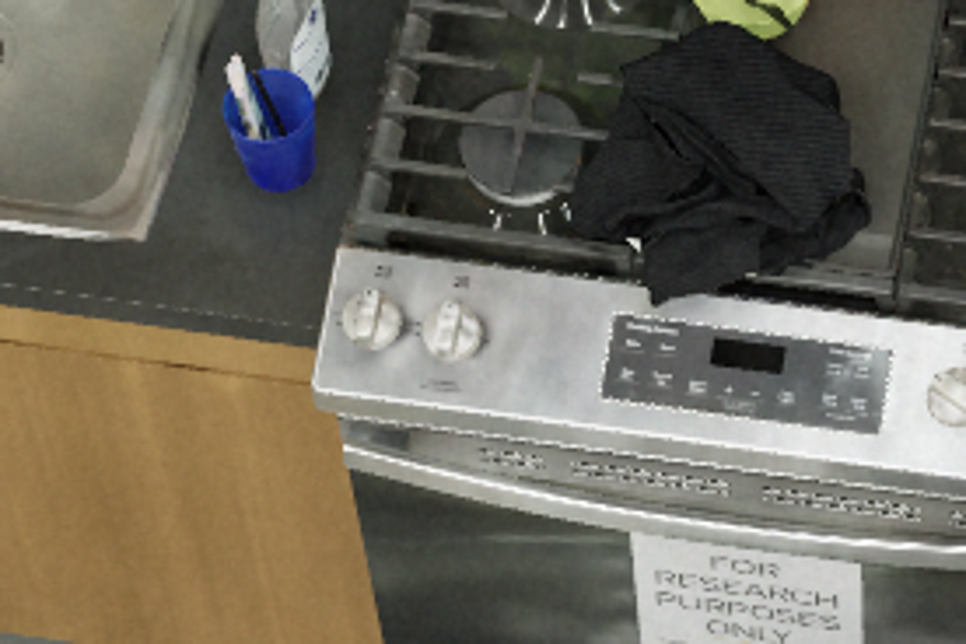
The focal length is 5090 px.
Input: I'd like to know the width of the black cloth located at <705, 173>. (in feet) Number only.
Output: 0.9
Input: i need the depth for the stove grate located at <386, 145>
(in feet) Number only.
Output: 14.9
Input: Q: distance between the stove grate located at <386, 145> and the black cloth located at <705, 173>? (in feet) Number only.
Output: 1.0
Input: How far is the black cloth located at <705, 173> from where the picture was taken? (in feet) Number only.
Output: 14.7
